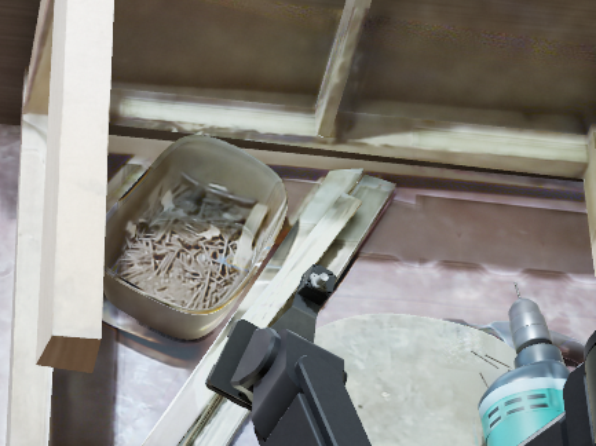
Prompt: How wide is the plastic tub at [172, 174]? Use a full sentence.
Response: The breadth of the plastic tub at [172, 174] is about 16 cm.

